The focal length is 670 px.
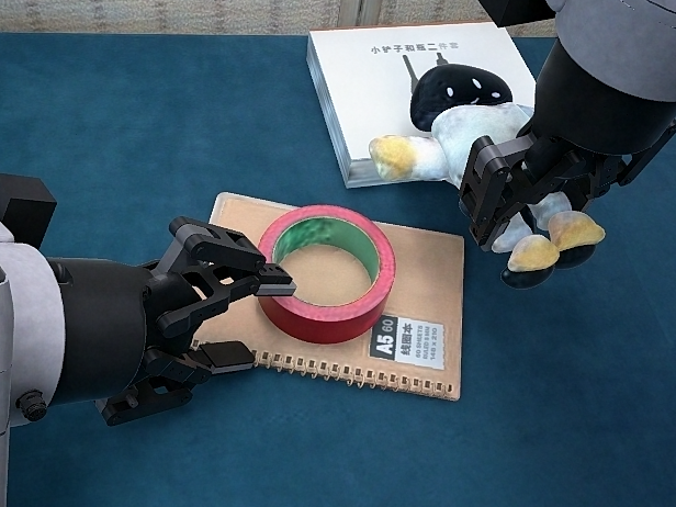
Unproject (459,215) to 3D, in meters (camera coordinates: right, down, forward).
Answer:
(0.106, -0.033, 0.585)

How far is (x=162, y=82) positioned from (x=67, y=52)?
10.2cm

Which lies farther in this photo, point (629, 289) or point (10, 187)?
point (629, 289)

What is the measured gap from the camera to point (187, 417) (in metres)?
0.458

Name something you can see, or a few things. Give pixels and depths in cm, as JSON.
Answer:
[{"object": "pink tape roll", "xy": [342, 223], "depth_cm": 51.9}]

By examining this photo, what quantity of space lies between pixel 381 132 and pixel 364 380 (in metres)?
0.220

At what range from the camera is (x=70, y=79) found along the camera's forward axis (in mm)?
630

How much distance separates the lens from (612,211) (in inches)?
23.92

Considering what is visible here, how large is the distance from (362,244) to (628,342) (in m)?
0.225

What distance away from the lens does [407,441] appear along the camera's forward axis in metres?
0.465

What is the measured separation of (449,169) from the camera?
0.474 metres

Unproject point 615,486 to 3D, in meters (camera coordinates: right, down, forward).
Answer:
(0.192, 0.161, 0.462)

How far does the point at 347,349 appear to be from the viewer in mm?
495

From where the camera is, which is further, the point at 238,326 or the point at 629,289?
the point at 629,289

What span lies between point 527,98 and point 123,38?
1.316 feet

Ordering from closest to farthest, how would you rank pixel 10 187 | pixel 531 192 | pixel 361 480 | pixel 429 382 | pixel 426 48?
1. pixel 10 187
2. pixel 531 192
3. pixel 361 480
4. pixel 429 382
5. pixel 426 48

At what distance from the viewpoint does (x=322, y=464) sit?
450mm

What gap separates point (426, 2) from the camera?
2.681 ft
